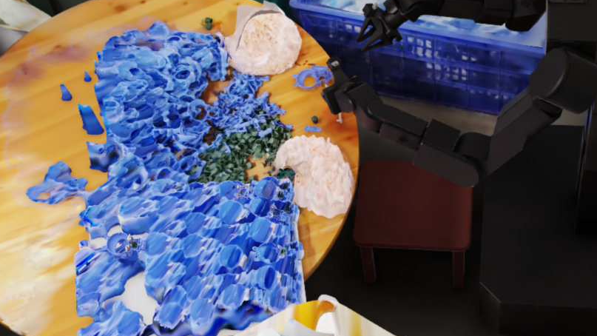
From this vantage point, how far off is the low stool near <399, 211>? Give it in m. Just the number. 3.84
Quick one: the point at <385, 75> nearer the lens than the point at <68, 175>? no
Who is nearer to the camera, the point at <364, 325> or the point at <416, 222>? point at <364, 325>
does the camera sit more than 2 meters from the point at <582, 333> yes
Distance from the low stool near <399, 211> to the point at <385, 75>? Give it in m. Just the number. 0.65
